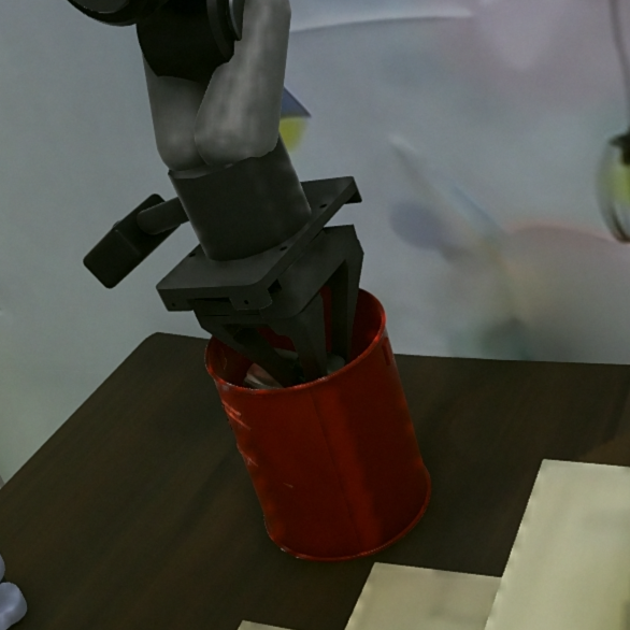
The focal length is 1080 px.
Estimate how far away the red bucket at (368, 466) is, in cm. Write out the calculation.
True size ~ 9.1 cm
Edge pixels: (244, 460), (408, 407)
Size in pixels = sqrt((408 - 244)**2 + (460 - 407)**2) = 172 px
Distance from the camera = focal length * true size / size in pixels = 1080 * 9.1 / 172 = 57.1 cm
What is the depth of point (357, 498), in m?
0.560
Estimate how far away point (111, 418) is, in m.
0.751
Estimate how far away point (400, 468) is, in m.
0.572
